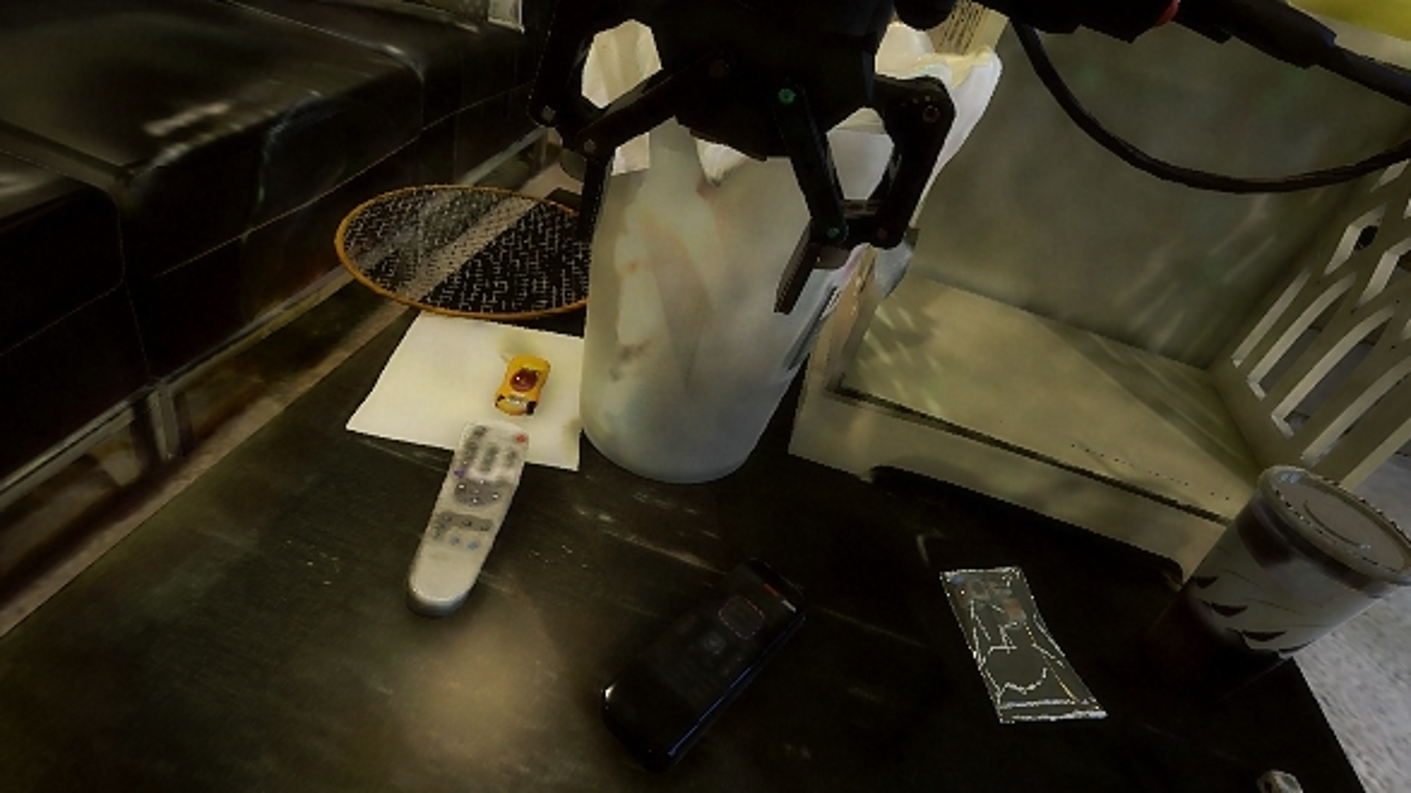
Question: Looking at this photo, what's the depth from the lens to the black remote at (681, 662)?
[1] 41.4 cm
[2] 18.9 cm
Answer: 1

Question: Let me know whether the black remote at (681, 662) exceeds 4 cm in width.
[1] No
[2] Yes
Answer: 2

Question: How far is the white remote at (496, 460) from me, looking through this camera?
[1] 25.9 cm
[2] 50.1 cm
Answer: 2

